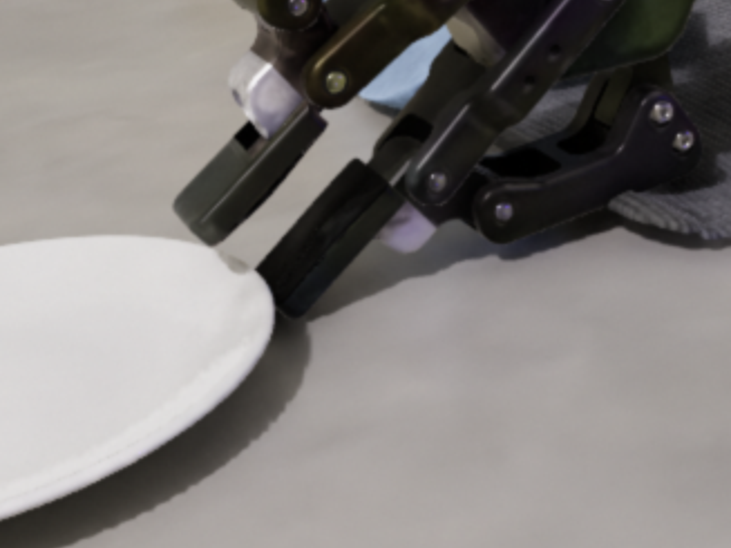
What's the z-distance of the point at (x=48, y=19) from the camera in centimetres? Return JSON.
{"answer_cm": 72.7}
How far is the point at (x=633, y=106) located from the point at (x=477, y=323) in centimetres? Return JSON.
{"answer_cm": 6.8}
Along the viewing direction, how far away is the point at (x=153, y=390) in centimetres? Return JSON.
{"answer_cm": 34.4}
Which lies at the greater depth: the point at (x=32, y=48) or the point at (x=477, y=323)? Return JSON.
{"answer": "point at (x=32, y=48)"}
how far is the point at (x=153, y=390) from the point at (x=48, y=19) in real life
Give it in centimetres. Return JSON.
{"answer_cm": 41.8}
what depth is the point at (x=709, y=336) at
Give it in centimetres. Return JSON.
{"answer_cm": 33.4}
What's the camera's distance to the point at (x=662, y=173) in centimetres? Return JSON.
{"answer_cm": 39.1}
